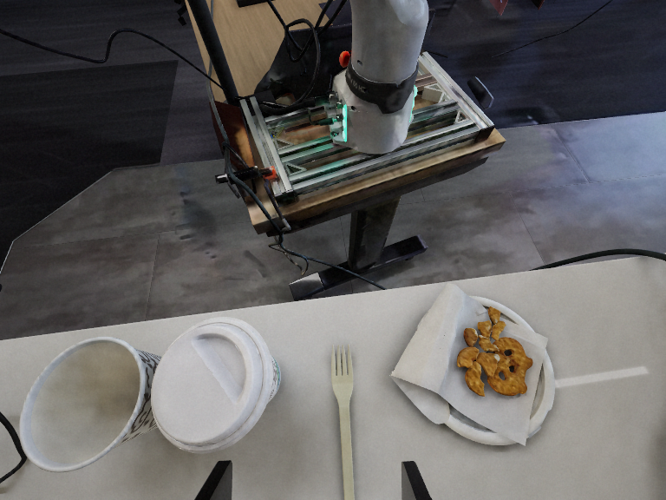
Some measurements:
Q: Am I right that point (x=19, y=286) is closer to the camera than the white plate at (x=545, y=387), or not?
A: no
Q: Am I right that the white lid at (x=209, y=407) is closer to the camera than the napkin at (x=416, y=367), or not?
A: yes
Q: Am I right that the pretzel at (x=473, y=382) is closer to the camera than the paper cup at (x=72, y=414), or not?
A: no
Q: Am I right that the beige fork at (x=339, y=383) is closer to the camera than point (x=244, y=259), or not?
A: yes
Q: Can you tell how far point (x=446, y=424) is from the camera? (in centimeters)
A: I'd say 29.1 cm.
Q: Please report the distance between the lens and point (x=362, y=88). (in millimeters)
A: Depth: 460 mm.
